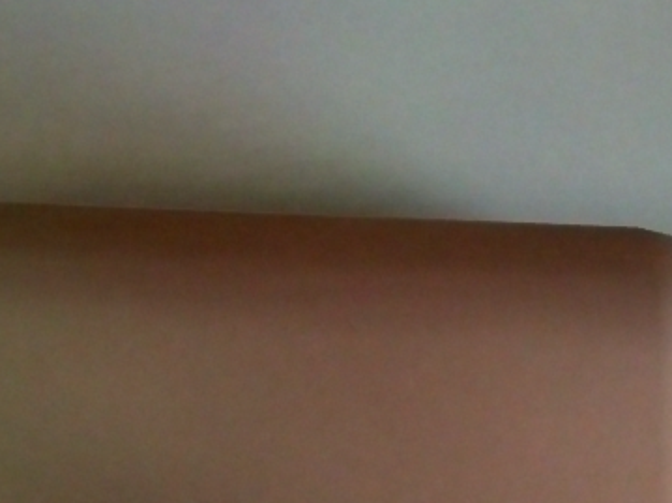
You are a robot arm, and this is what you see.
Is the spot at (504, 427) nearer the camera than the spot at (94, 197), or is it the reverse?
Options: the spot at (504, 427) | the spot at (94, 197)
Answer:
the spot at (504, 427)
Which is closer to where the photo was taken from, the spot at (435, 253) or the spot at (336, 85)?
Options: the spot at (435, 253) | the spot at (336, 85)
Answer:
the spot at (435, 253)
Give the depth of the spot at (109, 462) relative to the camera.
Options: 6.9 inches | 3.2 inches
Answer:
3.2 inches
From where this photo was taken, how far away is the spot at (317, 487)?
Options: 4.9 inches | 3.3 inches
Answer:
3.3 inches
